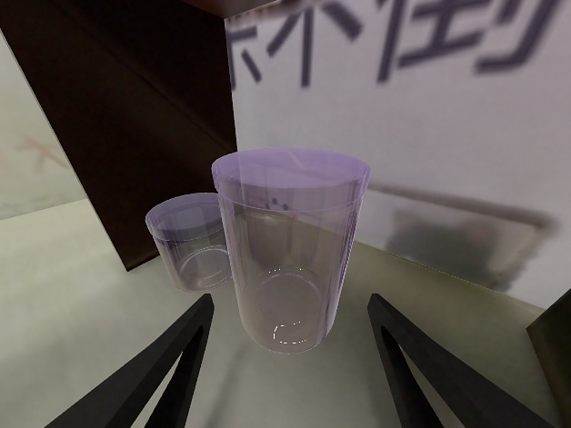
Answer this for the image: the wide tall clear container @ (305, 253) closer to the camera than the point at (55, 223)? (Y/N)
Y
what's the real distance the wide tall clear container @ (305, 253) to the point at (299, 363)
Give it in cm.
10.8 centimetres
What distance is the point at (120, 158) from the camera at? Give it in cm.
18.5 centimetres
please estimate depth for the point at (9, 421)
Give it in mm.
115 millimetres
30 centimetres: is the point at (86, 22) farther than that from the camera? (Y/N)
N
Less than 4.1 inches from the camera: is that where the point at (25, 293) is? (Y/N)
N
